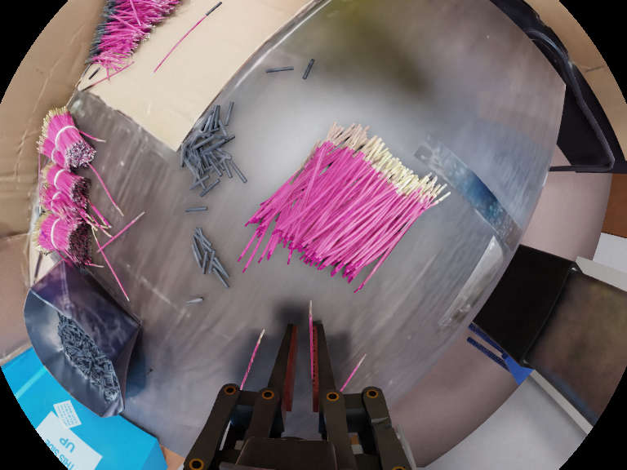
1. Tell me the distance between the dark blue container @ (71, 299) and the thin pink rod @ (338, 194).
~258 millimeters.
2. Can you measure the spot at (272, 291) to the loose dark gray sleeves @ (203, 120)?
~146 millimeters.
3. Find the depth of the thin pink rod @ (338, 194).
~143 millimeters.
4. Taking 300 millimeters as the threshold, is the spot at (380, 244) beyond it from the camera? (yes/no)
No.
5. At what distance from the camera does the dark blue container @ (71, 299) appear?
~129 millimeters.
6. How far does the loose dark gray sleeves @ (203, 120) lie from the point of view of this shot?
~152 millimeters.
